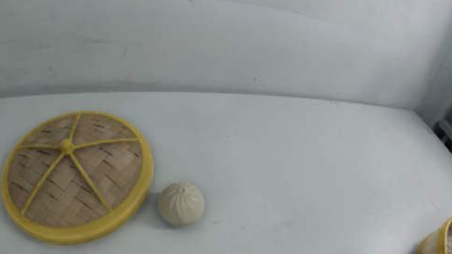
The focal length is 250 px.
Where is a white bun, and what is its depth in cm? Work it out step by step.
Position in the image: (189, 206)
Endpoints: (158, 203), (203, 203)
Size in the image = 203 - 158 = 45 px
Real size ~ 5.0 cm
Depth = focal length * real size / size in the image = 250 * 5.0 / 45 = 27.8 cm
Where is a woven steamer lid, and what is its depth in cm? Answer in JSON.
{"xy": [49, 196], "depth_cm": 23.7}
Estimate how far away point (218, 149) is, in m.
0.380
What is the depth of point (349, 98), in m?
0.605
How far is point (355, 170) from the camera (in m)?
0.403
